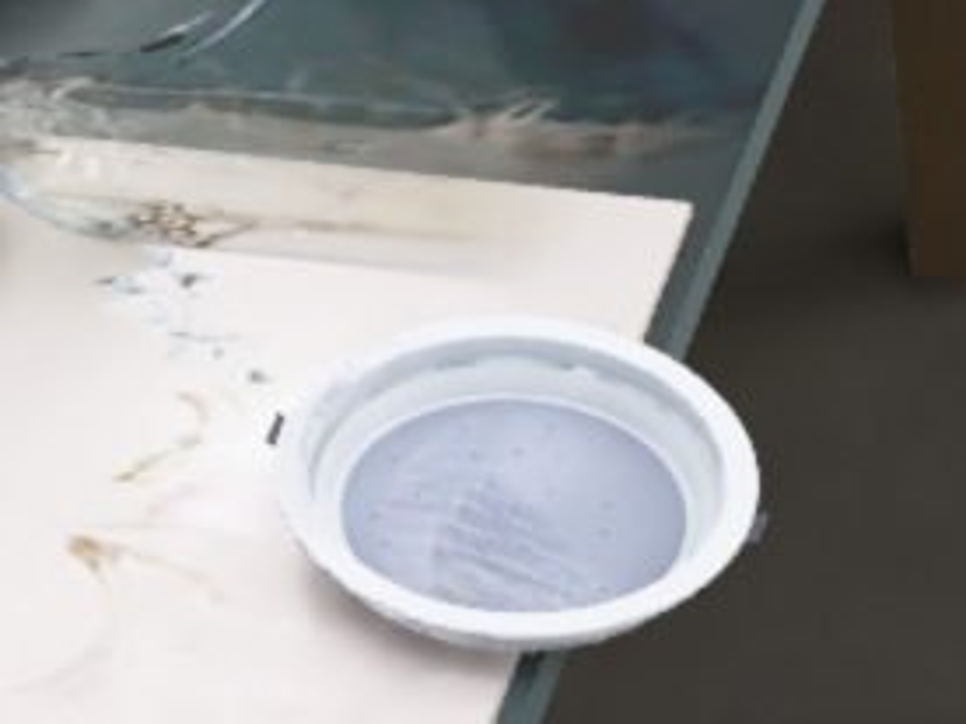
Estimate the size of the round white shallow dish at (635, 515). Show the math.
True size ≈ 17.1 cm
Opposite edges: (290, 528), (744, 437)
Size in the image = √((744 - 290)² + (528 - 437)²) = 463 px
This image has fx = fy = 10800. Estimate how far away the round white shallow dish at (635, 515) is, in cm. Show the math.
Depth = focal length × true size / size in the image = 10800 × 17.1 / 463 = 398.9 cm
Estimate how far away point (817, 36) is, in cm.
488.2
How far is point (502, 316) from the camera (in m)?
3.928
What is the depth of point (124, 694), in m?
3.829
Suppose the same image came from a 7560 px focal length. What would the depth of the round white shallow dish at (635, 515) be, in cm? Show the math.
Depth = focal length × true size / size in the image = 7560 × 17.1 / 463 = 279.2 cm
